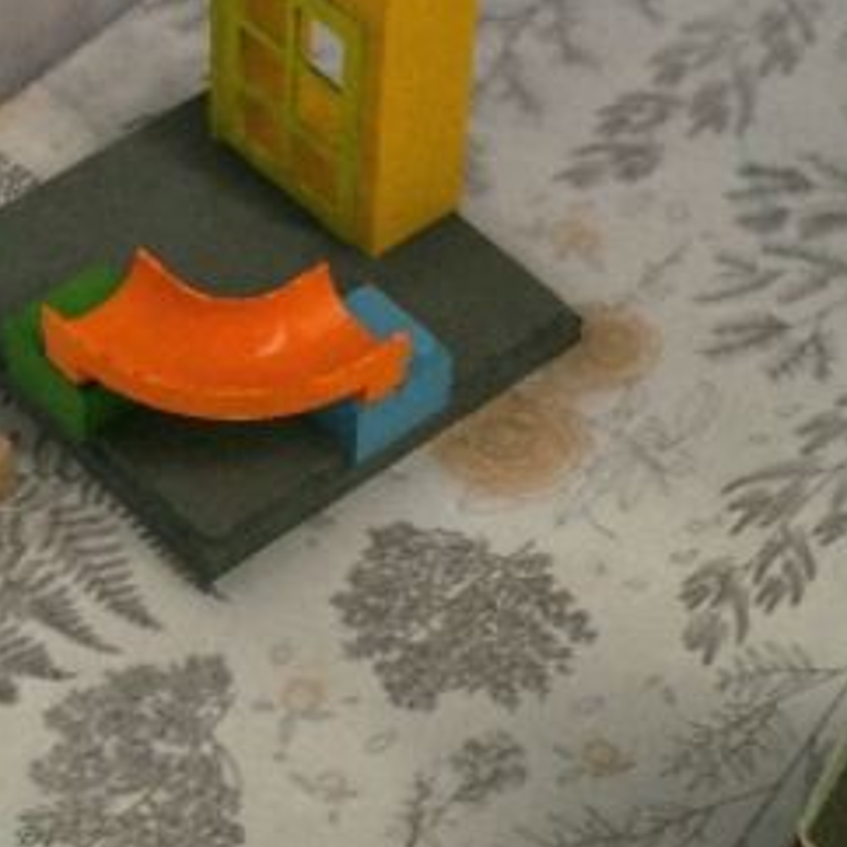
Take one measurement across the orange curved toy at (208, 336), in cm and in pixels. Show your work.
Real span ≈ 9.0 cm
Opposite edges: (42, 323), (409, 352)
Apparent span = √((409 − 42)² + (352 − 323)²) = 368 px
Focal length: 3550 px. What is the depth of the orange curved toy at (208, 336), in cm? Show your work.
Depth = focal length × real span ÷ apparent span = 3550 × 9.0 ÷ 368 = 86.8 cm
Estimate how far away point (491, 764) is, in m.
0.839
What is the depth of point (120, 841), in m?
0.821
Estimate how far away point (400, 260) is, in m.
0.928
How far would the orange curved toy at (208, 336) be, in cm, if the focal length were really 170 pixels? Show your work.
Depth = focal length × real span ÷ apparent span = 170 × 9.0 ÷ 368 = 4.2 cm
